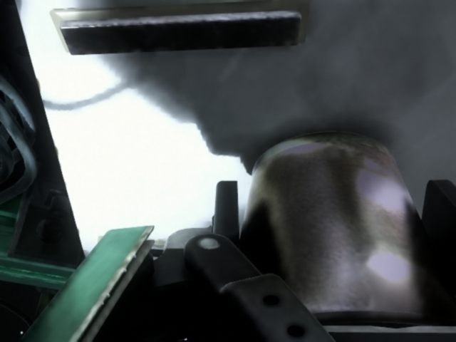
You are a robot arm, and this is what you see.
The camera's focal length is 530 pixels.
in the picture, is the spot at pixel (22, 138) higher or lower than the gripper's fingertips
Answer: higher
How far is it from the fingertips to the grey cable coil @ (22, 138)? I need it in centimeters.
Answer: 13.1
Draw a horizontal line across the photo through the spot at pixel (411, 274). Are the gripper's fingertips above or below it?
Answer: above
